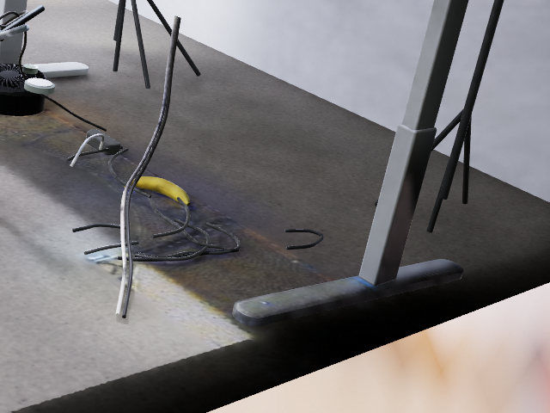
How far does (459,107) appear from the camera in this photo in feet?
10.877

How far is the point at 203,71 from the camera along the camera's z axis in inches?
145.73

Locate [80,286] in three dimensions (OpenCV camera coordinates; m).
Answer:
(-0.383, 0.156, 2.066)

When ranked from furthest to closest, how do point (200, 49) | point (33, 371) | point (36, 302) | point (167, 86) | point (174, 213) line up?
point (200, 49) → point (174, 213) → point (167, 86) → point (36, 302) → point (33, 371)

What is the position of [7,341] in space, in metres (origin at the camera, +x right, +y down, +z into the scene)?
(-0.466, 0.234, 1.828)

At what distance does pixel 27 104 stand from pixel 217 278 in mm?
975

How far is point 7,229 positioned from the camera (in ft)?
7.324

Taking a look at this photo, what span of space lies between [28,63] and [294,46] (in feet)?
3.109

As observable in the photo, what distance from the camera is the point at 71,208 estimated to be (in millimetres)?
2398

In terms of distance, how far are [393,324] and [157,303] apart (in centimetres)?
49.5

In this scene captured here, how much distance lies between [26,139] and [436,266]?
1112 mm

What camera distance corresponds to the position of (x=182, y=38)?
4.091 meters

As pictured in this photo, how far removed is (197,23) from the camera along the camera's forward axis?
13.402ft

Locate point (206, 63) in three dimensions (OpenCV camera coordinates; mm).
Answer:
(-248, -520, 3819)

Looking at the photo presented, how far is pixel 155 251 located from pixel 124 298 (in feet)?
0.797

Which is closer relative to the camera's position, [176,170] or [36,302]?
[36,302]

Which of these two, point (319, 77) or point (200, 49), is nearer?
point (319, 77)

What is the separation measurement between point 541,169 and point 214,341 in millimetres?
1529

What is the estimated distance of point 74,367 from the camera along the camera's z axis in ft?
5.884

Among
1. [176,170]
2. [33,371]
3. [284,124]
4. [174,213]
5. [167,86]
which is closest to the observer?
[33,371]

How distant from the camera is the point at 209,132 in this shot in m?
3.102

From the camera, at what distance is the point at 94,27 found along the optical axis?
3958 millimetres
